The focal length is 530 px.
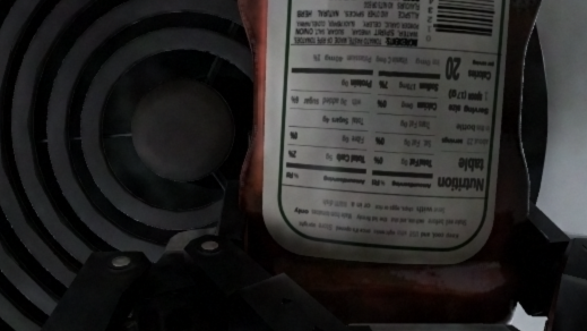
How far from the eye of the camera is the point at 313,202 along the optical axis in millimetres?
128

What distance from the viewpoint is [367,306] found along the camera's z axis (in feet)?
0.402

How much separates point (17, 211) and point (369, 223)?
128mm

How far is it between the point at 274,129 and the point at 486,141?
0.050 m

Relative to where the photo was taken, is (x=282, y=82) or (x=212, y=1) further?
(x=212, y=1)

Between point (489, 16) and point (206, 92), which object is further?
point (206, 92)

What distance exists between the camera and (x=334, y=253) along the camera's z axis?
0.128 m

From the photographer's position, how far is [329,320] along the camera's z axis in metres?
0.088

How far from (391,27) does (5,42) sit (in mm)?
133

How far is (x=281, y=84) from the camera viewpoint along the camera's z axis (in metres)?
0.128

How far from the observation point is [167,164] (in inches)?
7.24

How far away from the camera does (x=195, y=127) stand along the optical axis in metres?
0.183

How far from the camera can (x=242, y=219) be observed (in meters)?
0.133

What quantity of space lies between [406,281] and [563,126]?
0.110 m

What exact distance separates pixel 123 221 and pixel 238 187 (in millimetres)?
94

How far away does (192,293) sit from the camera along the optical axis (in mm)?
111

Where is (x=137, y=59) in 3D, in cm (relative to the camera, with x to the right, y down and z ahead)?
(-5.3, -3.6, 18.0)

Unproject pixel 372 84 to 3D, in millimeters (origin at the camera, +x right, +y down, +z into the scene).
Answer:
(18, -18, 122)

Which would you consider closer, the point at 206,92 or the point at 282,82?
the point at 282,82

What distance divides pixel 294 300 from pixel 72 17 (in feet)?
0.445

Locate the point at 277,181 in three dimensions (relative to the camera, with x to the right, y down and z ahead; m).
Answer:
(-0.004, 0.004, 0.131)
